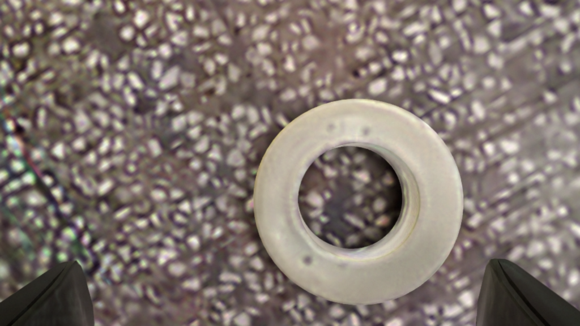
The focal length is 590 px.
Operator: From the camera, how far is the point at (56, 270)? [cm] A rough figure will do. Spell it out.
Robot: nine centimetres
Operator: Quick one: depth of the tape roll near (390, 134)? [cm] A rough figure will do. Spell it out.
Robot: twelve centimetres
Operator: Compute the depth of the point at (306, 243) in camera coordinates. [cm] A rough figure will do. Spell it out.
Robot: twelve centimetres
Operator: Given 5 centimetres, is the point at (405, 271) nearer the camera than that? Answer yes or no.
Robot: no
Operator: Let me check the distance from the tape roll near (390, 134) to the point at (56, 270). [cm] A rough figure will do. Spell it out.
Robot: seven centimetres
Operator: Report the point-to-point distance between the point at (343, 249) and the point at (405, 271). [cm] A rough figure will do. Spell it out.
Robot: two centimetres
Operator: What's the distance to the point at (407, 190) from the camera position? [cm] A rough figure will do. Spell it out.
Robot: thirteen centimetres
